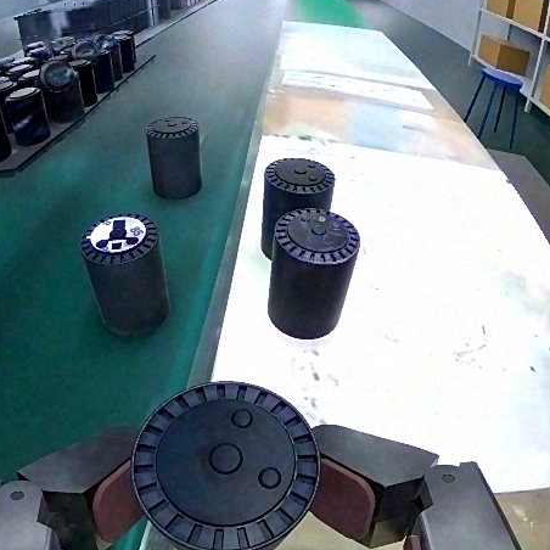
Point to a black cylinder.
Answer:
(207, 501)

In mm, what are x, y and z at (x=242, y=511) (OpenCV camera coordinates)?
(-7, 69, 106)

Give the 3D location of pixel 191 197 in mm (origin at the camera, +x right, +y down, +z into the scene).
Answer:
(-97, -91, 468)

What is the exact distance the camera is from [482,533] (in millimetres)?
94

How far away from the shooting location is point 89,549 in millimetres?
116

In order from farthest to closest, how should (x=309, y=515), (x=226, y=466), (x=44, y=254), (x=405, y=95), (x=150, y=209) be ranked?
1. (x=405, y=95)
2. (x=150, y=209)
3. (x=44, y=254)
4. (x=309, y=515)
5. (x=226, y=466)

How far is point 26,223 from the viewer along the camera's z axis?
415mm

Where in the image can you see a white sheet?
[346, 88]

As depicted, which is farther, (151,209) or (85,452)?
(151,209)

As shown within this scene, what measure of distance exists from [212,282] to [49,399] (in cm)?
17.6

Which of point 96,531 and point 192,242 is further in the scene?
point 192,242

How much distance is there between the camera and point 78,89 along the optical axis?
0.579m

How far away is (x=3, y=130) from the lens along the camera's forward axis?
0.482 meters

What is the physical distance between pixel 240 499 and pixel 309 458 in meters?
0.027

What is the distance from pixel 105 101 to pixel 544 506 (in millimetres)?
874

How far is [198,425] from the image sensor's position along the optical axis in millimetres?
125

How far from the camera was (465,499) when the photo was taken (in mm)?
110

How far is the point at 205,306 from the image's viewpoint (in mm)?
350

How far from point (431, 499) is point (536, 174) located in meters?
1.264
